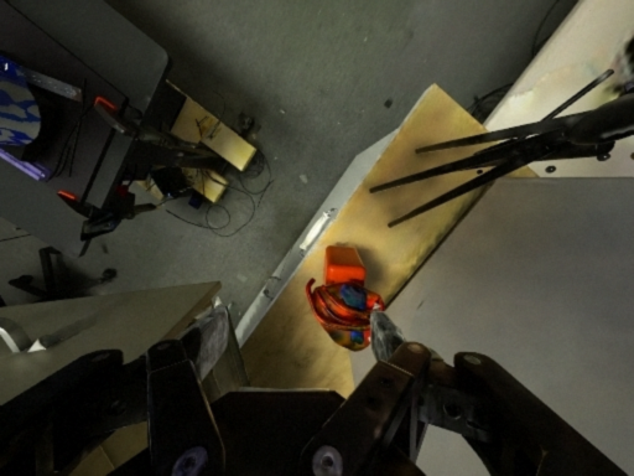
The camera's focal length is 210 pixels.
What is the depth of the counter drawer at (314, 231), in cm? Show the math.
Physical size: about 12.9 cm
Opposite edges: (299, 253), (332, 208)
Size in the image = sqrt((332 - 299)^2 + (253 - 208)^2) = 56 px
Distance from the camera = focal length * physical size / size in the image = 210 * 12.9 / 56 = 48.4 cm
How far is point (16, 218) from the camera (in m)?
0.55
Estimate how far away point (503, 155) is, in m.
0.17
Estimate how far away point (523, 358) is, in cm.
16.9
